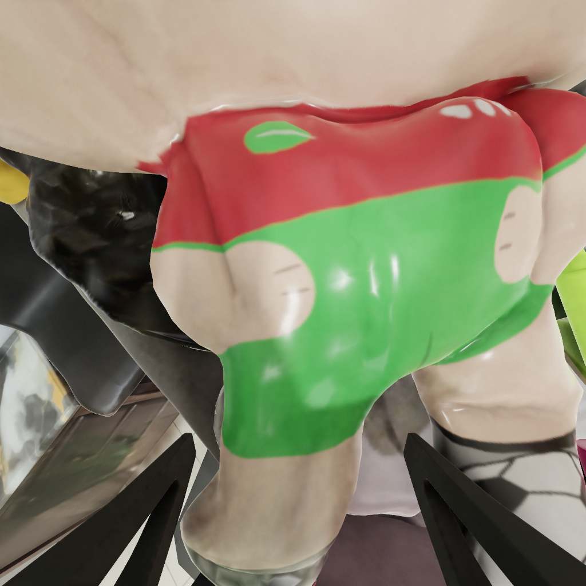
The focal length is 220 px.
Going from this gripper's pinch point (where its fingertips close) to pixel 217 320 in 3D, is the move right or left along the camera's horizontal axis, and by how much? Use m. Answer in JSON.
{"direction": "left", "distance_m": 0.028}

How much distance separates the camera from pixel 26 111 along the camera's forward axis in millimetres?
70

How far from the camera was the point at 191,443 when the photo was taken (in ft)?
0.315

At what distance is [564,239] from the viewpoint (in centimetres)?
7.5

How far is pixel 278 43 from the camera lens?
2.30 inches

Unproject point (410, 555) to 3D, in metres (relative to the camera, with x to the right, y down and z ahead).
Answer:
(0.078, 0.176, 0.150)

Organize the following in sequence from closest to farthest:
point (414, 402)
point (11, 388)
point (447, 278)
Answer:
point (447, 278) → point (414, 402) → point (11, 388)

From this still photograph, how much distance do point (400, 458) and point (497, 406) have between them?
77mm

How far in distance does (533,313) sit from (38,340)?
0.990 meters

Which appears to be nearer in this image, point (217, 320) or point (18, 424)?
point (217, 320)

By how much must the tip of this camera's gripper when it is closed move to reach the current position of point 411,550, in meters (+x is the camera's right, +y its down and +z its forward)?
(0.076, 0.108, 0.053)

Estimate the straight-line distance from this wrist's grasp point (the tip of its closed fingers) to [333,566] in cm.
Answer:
15.1

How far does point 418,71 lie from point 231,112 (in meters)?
0.058

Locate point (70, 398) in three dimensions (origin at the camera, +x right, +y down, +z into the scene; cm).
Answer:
(-58.0, 27.3, 58.4)

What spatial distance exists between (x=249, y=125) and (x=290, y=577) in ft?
0.545

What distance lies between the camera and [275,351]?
66 mm

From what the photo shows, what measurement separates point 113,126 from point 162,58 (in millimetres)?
30

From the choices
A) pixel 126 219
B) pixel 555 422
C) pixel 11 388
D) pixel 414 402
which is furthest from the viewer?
pixel 11 388

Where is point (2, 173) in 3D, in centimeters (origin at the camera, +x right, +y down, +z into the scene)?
(-41.3, -17.0, 32.0)

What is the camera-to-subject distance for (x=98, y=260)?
7.40 inches

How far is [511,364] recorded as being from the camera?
0.234 feet

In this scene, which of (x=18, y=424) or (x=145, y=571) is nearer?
(x=145, y=571)

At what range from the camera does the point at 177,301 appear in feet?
0.258

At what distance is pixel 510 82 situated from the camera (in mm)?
80

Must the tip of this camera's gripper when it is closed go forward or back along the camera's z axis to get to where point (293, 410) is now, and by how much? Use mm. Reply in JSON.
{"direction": "back", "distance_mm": 29}

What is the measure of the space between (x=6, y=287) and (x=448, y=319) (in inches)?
37.55
